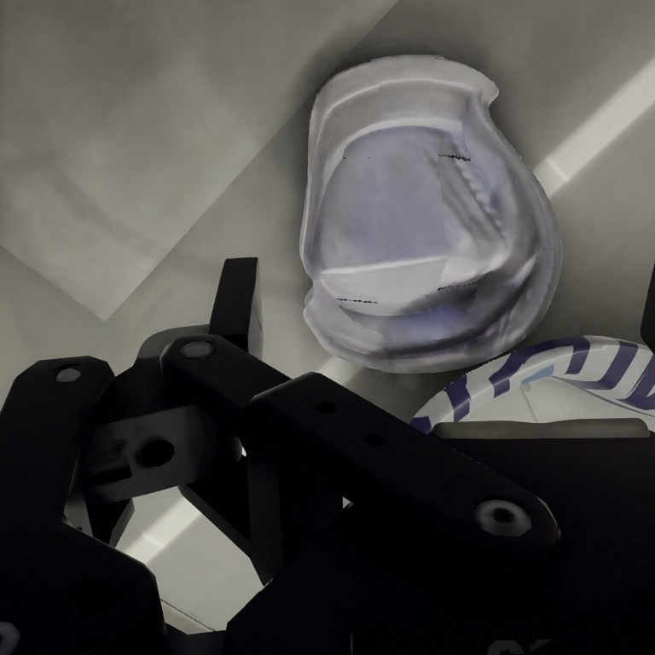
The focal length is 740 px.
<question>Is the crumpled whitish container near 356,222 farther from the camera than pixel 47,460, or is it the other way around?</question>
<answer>the crumpled whitish container near 356,222</answer>
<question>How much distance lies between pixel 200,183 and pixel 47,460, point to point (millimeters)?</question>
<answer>about 130mm</answer>
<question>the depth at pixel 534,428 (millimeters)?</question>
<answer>about 102mm</answer>
